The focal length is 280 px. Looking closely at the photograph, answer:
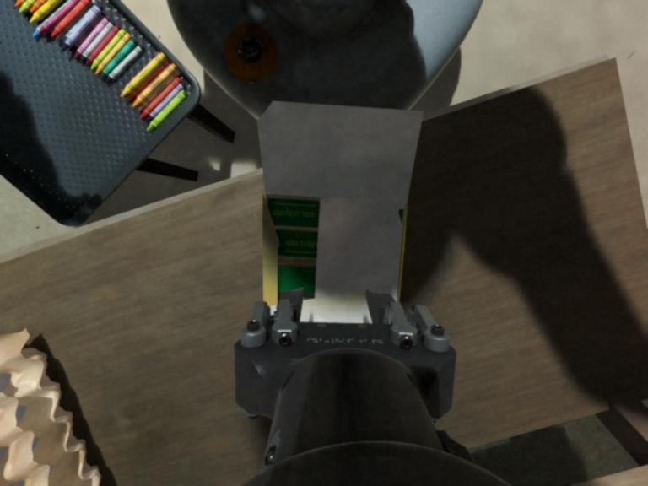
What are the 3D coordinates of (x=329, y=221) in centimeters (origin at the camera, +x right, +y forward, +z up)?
(0.6, 28.6, 2.2)

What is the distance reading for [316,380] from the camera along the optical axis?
7.9 cm

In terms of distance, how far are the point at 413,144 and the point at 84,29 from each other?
50.7 centimetres

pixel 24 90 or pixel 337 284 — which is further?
pixel 24 90

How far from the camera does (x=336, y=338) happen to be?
4.95 inches

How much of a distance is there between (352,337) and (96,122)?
0.54 metres

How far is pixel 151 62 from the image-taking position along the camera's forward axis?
1.405ft

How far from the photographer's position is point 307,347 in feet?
0.39

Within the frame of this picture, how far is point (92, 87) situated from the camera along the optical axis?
0.43m

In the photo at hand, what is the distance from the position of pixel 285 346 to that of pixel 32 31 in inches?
24.42

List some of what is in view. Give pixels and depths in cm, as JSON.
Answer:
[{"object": "crayon", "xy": [117, 48], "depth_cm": 42.2}, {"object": "plastic tray", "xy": [132, 164], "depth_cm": 43.6}]

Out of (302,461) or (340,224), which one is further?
(340,224)

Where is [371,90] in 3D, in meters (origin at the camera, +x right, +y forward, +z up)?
(0.086, 0.511, 0.274)

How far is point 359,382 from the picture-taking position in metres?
0.07

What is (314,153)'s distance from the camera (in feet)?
0.85

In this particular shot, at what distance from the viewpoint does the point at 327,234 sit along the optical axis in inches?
11.29

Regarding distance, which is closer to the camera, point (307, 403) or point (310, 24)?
point (307, 403)

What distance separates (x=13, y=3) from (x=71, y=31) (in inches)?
3.50
